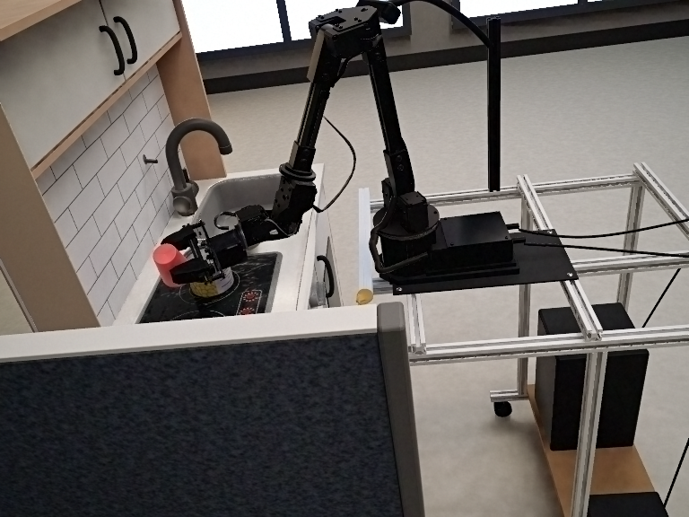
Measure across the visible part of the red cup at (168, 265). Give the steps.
Actual size ≈ 3.9 cm
Opposite edges: (158, 271), (186, 258)
Size in the image = √((186 - 158)² + (271 - 258)²) = 31 px
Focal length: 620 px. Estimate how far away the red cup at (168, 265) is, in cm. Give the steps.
Depth = focal length · actual size / size in the image = 620 · 3.9 / 31 = 78.0 cm
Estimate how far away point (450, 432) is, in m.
1.501
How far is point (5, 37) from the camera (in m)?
0.524
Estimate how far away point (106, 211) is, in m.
0.901
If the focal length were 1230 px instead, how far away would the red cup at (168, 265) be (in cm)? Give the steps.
Depth = focal length · actual size / size in the image = 1230 · 3.9 / 31 = 154.7 cm
